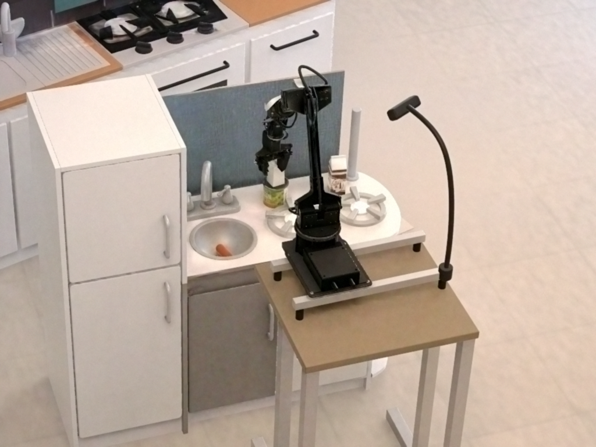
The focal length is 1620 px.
I'd like to know the width of the freezer door located at (145, 199).

0.26 meters

Can you measure the freezer door located at (145, 199) to the fridge door located at (107, 314)?

0.32 meters

